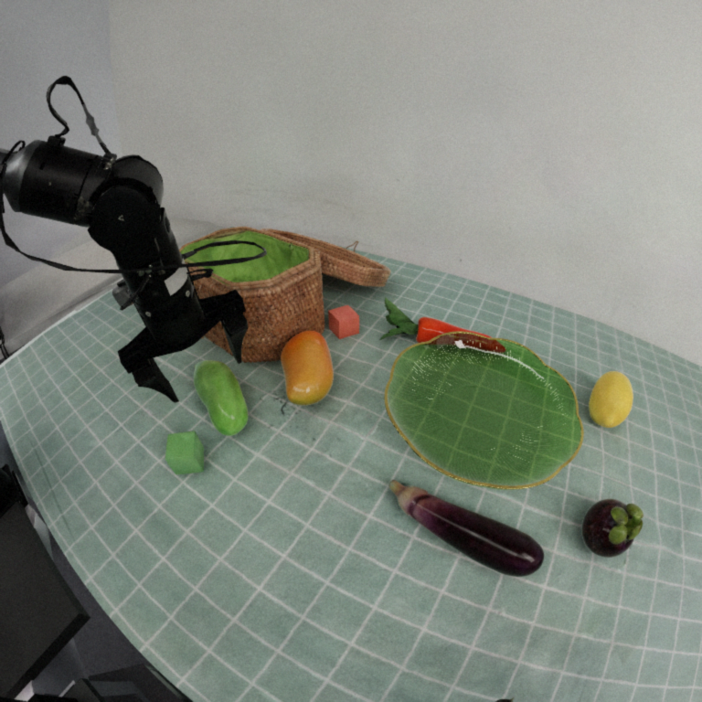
Which would the camera see as farther away: the yellow lemon @ (603, 403) or the purple eggplant @ (524, 550)?
Answer: The yellow lemon
As seen in the photo, which lies farther from the camera: the green elongated vegetable @ (217, 381) or the red block @ (346, 326)?
Answer: The red block
Between the green elongated vegetable @ (217, 381) and the yellow lemon @ (603, 403), what's the distance? No need to be exact.
Answer: Approx. 48 centimetres
Please report the distance between the lens and the dark purple mangosteen @ (611, 540). No need to be exact.
Answer: Approx. 22 centimetres
The orange yellow mango @ (299, 366) — depth? No need to be exact.
Answer: Approx. 41 centimetres
